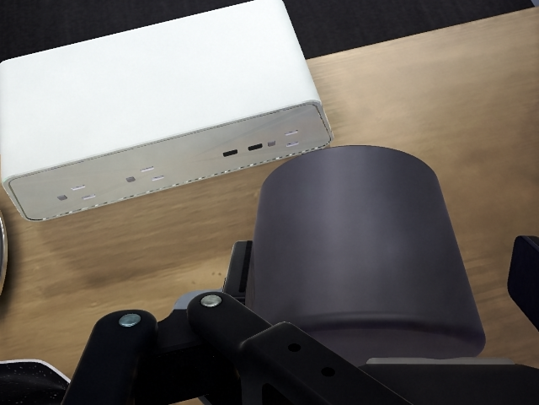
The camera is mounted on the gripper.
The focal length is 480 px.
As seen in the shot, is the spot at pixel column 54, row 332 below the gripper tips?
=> Yes
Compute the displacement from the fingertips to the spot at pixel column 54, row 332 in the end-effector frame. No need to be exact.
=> Left by 0.16 m, then down by 0.08 m, then forward by 0.06 m
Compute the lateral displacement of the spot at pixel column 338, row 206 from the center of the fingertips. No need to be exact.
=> Left by 0.01 m
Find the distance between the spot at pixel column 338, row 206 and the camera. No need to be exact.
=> 0.18 m
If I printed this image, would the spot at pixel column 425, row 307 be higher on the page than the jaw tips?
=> No
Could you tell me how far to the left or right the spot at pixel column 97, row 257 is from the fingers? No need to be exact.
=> Left by 0.14 m
